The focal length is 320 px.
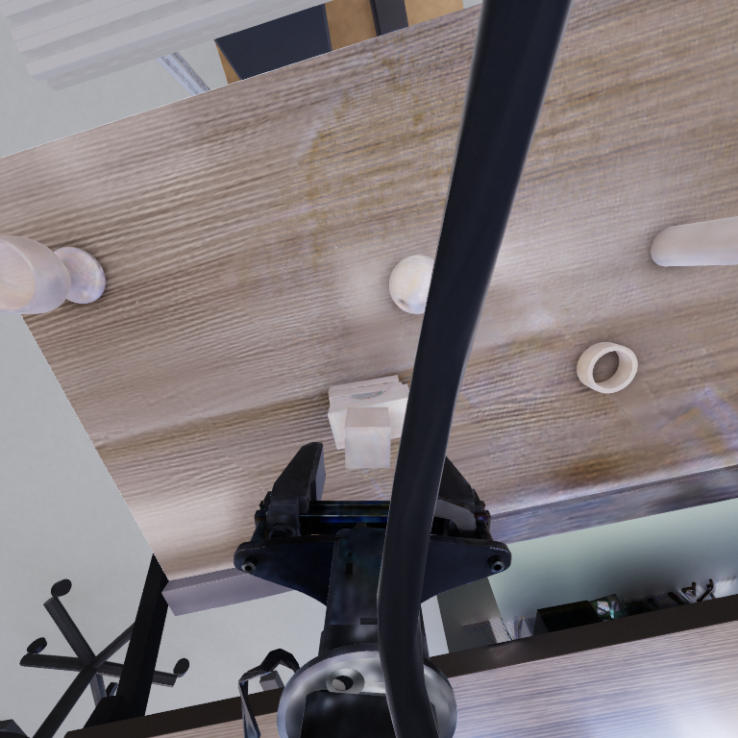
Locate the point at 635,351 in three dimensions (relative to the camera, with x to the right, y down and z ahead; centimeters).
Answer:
(23.0, -1.5, 28.0)

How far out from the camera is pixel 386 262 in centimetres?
25.9

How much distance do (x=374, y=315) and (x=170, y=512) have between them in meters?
0.284

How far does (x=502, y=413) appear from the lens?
29.6 cm

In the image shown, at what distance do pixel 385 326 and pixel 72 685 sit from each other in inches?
72.11

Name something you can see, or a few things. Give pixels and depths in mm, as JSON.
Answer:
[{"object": "goblet", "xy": [47, 271], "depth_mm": 211}, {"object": "cube", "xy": [366, 430], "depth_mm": 200}, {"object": "wooden cylinder", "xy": [716, 240], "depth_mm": 208}, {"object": "ring", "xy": [624, 380], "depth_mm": 273}]

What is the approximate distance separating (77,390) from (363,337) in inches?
10.24

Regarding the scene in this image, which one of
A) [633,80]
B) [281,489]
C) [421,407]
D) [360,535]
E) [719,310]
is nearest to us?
[421,407]

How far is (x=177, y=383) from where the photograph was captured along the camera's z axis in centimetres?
28.7

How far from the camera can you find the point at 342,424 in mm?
233

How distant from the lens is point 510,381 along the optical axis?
0.287 meters

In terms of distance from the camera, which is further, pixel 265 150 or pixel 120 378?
pixel 120 378

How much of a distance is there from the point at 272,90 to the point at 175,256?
0.456ft

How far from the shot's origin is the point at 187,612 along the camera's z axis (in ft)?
1.137

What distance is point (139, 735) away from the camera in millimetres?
218

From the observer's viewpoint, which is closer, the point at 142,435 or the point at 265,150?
the point at 265,150

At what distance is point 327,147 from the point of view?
0.236 meters

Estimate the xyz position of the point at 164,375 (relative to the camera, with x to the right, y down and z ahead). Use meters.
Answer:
(-0.180, 0.005, 0.285)
